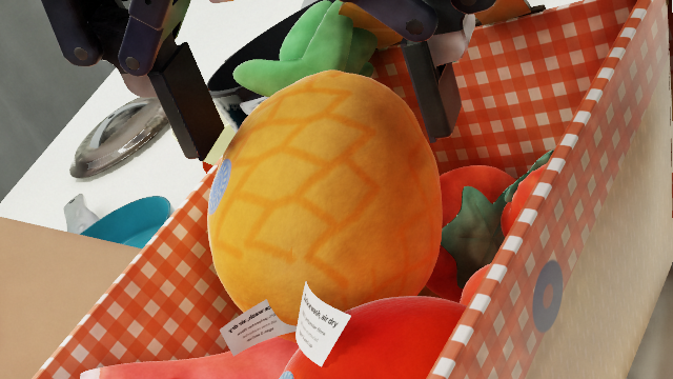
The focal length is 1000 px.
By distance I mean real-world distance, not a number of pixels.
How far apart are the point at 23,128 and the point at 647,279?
1417mm

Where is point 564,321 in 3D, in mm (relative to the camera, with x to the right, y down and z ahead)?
(67, 39, 293)

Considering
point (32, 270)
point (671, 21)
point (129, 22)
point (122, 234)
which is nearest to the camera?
point (129, 22)

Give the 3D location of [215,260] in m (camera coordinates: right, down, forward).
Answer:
(-0.043, 0.025, 0.351)

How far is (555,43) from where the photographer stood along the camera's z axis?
1.213 ft

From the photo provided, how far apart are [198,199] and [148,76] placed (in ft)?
0.262

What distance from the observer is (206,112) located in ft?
1.181

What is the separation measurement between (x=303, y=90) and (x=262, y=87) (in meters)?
0.051

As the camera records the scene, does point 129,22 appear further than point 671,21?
No

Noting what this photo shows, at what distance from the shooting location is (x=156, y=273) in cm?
38.7

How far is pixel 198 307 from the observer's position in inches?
15.51

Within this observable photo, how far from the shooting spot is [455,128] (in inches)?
16.31

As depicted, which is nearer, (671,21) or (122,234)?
(671,21)

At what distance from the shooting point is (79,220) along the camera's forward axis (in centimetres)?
68.8

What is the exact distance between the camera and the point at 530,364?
10.88 inches

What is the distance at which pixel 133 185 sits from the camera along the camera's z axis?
2.473 ft

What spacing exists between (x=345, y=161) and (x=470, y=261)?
0.074 metres
